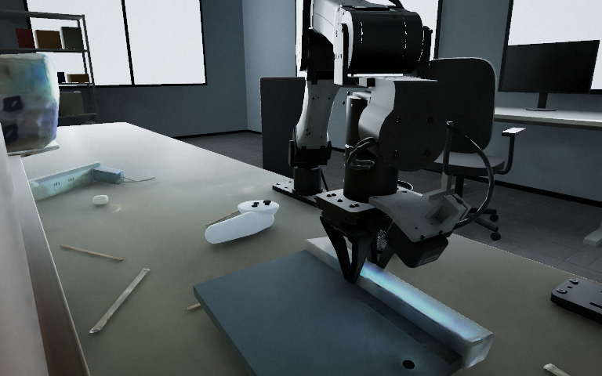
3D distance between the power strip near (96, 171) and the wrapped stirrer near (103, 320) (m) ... 0.676
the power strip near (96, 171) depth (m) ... 1.012
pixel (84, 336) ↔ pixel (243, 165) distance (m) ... 0.823
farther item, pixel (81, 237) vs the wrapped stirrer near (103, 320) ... pixel (81, 237)
